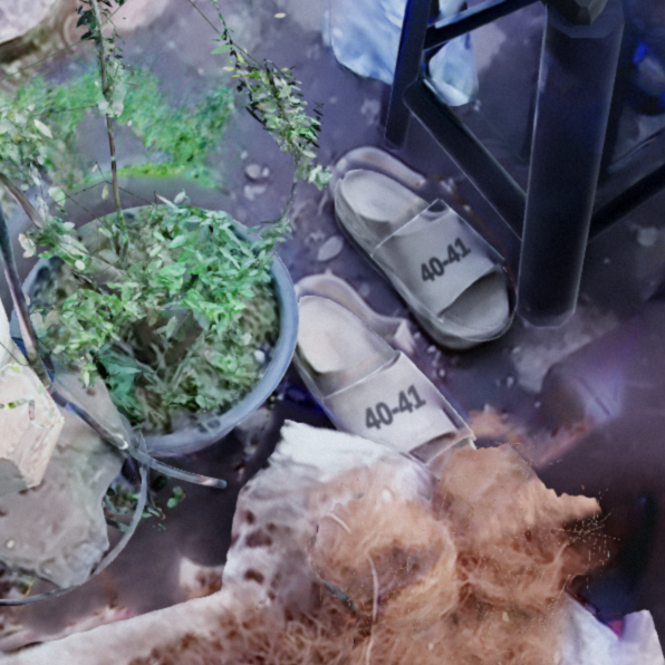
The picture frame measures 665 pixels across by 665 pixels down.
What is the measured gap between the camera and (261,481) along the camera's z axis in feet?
3.998

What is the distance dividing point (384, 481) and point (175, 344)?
248 millimetres

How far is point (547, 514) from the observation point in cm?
122.9

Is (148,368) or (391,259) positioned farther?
(391,259)

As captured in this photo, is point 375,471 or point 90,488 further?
point 375,471

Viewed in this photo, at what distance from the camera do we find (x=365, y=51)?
155.1 centimetres

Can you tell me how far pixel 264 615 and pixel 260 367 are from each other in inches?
9.81

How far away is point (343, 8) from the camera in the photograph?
1.576 m

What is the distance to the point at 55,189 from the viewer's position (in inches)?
45.95

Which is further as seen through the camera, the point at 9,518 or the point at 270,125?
the point at 9,518

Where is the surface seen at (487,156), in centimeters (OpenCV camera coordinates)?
(17.8, -20.2, 137.5)

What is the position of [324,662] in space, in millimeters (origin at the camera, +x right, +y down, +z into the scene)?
(-8, 305, 1114)

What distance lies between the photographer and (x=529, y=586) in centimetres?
116.7

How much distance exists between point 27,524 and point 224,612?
0.218 meters

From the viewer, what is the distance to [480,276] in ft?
4.453

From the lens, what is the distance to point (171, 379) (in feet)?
3.927

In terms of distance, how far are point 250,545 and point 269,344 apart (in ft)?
0.680
